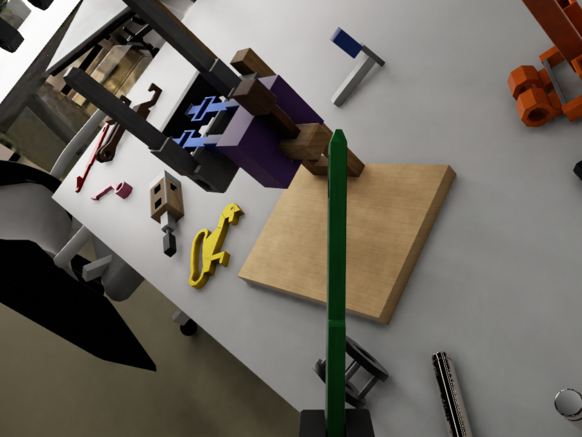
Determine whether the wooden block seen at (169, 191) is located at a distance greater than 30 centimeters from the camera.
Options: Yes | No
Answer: Yes
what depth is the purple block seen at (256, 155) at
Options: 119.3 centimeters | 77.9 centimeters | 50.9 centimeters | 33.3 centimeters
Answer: 33.3 centimeters
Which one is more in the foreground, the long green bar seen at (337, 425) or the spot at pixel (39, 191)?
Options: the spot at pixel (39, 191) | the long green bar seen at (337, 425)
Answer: the long green bar seen at (337, 425)
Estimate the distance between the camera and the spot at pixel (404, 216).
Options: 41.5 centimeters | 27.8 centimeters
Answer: 41.5 centimeters
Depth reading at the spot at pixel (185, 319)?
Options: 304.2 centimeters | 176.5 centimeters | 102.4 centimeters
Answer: 176.5 centimeters
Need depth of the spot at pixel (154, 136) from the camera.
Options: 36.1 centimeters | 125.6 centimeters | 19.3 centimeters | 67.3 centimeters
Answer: 36.1 centimeters
